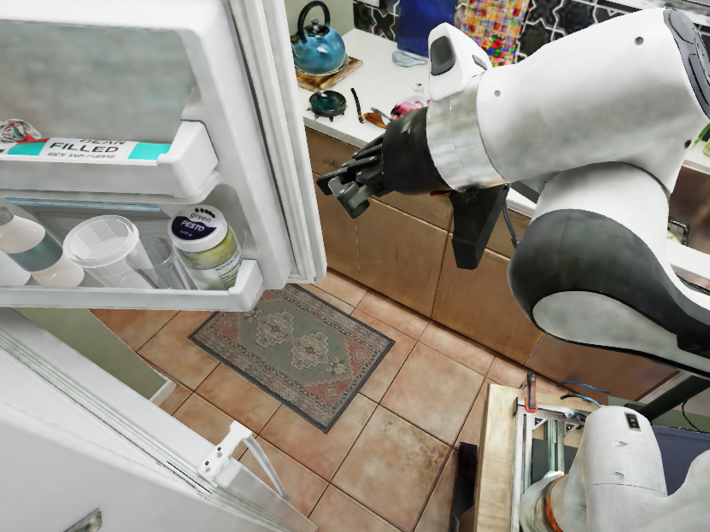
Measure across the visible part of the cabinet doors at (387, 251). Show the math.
Actual span ~ 39.6 cm
Opposite edges: (357, 238), (439, 274)
Span in the image = sqrt((439 - 357)**2 + (274 - 238)**2) = 90 px
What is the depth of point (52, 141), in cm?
45.8
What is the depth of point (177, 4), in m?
0.382
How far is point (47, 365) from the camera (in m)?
0.690
